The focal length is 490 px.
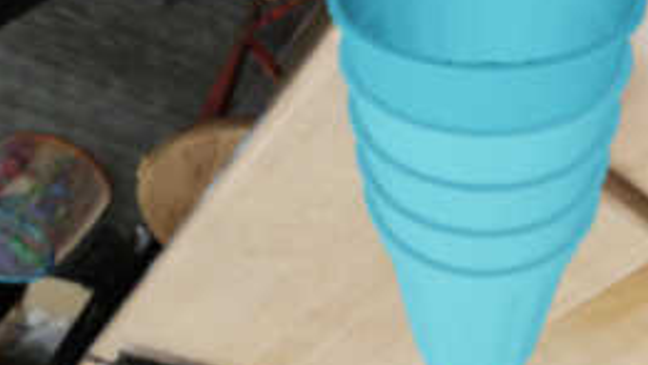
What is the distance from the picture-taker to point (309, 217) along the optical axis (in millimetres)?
241

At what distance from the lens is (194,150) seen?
2.245 ft

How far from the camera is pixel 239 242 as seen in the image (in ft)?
0.859

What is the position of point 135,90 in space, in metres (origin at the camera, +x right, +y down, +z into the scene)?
(-0.502, -0.292, 1.579)

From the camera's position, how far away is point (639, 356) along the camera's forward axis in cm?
26.7

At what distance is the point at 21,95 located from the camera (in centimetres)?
169.2

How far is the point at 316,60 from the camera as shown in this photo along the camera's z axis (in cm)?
18.2

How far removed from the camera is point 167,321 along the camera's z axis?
32.0cm

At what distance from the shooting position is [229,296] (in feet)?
0.965

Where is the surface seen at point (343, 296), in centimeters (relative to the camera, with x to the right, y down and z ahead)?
(1.6, 5.5, 27.7)

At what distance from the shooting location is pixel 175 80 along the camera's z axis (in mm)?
1520
